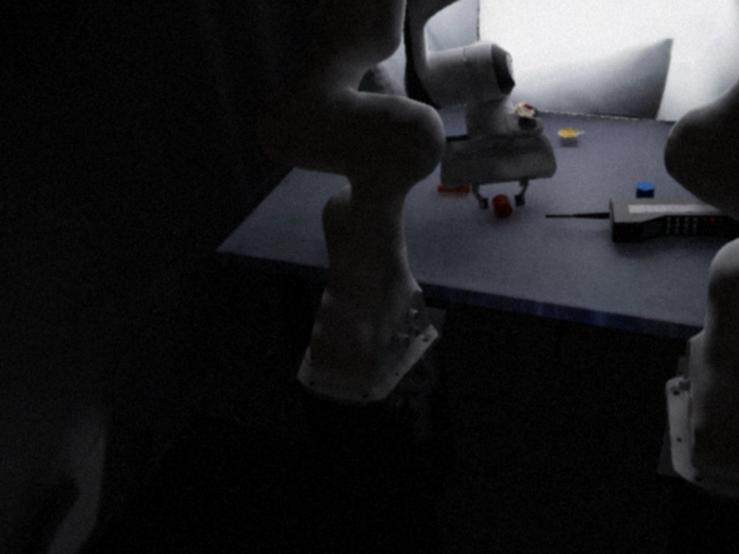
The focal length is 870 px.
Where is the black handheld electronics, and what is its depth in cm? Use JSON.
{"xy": [633, 215], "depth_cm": 139.5}
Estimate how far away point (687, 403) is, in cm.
108.4
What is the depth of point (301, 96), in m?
1.10
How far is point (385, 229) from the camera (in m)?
1.15
